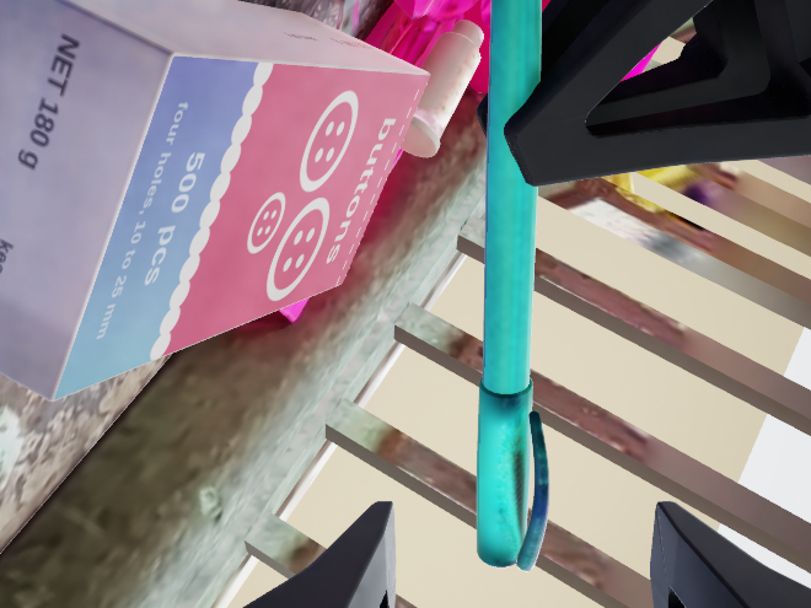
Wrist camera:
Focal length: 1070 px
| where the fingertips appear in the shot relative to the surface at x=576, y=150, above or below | below |
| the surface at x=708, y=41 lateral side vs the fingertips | right |
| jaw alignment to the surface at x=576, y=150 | 1.3 cm right, 4.0 cm up |
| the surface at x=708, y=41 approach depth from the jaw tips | 11.5 cm |
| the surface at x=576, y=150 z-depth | 21.5 cm |
